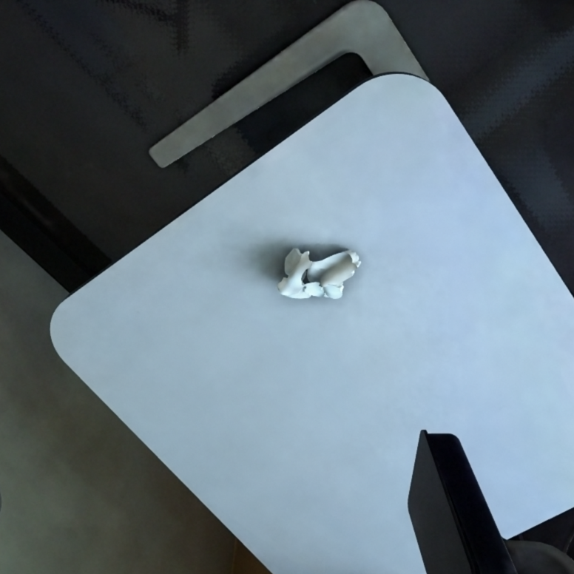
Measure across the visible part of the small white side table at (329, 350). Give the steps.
True size ≈ 35.3 cm
Endpoints: (165, 463), (522, 218)
Size in the image = √((522 - 165)² + (463 - 218)²) = 433 px
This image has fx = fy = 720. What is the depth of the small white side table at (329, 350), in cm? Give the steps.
Distance from the camera = focal length × true size / size in the image = 720 × 35.3 / 433 = 58.7 cm
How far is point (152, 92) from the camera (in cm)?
109.0
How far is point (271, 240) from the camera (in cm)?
53.5
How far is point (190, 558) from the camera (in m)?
0.98
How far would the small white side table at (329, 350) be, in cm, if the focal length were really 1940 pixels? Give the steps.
Distance from the camera = focal length × true size / size in the image = 1940 × 35.3 / 433 = 158.2 cm
